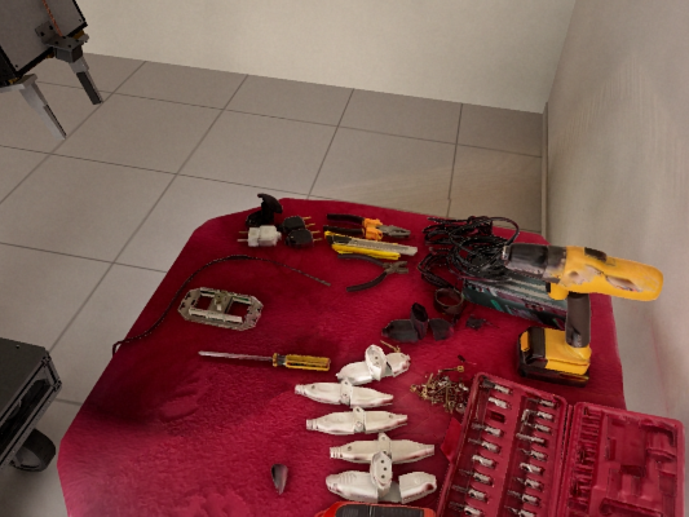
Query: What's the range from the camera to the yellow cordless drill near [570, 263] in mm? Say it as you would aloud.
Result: seven hundred thirty-eight millimetres
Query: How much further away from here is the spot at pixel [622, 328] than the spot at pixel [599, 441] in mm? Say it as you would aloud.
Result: four hundred thirty-four millimetres
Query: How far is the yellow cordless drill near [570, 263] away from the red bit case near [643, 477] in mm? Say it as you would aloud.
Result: two hundred sixty-two millimetres
